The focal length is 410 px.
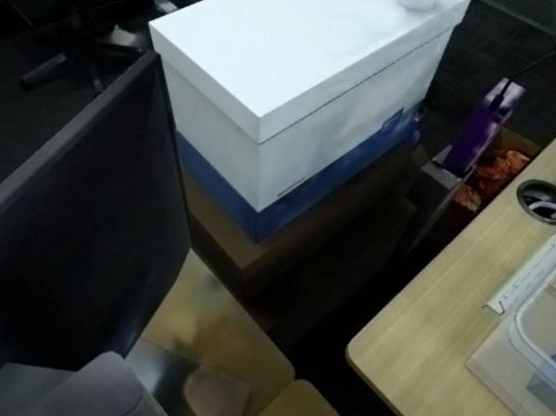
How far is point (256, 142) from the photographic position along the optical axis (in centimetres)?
66.0

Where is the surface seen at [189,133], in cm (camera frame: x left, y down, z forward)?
(19.0, -16.2, 88.5)

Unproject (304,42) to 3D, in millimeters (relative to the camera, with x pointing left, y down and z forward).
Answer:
(-44, -282, 701)

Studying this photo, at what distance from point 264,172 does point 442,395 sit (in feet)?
1.393

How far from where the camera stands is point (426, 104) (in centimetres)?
219.1

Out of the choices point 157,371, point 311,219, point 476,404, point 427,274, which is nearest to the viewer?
point 476,404

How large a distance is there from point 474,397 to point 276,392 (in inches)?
11.61

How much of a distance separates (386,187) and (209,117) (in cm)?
64.8

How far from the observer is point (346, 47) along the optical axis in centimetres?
69.6

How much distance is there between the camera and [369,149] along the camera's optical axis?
99.9 centimetres

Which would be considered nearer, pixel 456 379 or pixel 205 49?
pixel 456 379

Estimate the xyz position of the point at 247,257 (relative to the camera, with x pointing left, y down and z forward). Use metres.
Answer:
(0.067, 0.108, 0.912)

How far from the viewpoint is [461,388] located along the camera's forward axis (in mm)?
529

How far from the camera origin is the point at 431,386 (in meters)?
0.527

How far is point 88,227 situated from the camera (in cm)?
34.1

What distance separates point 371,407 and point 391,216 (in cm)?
62.4

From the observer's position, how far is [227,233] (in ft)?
3.099

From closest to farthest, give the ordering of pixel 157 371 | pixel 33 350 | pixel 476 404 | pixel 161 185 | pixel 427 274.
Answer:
pixel 33 350
pixel 161 185
pixel 476 404
pixel 427 274
pixel 157 371

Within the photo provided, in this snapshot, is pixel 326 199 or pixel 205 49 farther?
pixel 326 199

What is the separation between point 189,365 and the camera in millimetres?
673

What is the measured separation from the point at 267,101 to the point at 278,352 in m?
0.416

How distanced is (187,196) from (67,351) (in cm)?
63.4
